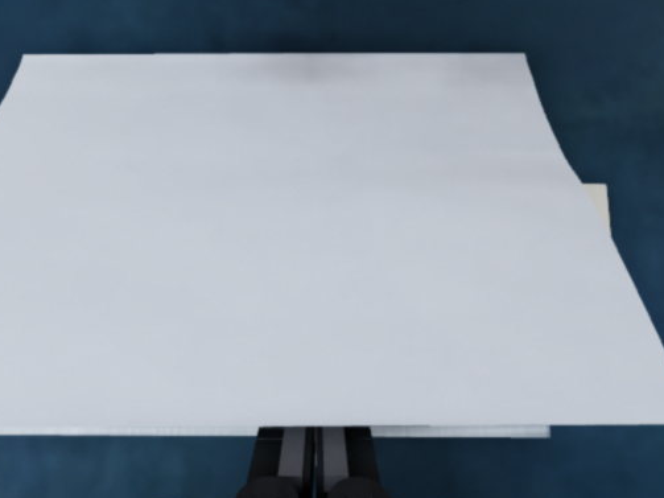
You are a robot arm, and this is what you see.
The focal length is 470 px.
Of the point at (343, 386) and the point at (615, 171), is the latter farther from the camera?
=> yes
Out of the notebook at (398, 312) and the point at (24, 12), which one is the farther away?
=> My answer is the point at (24, 12).
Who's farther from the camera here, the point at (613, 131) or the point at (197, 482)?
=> The point at (613, 131) is further.
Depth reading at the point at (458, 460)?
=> It's about 177 millimetres away.
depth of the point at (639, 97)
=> It's about 211 millimetres away.
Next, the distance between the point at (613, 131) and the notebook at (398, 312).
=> Roughly 150 millimetres in a straight line.
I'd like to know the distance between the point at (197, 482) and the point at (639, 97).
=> It comes to 245 millimetres.
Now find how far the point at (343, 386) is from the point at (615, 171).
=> Somewhere around 163 millimetres.
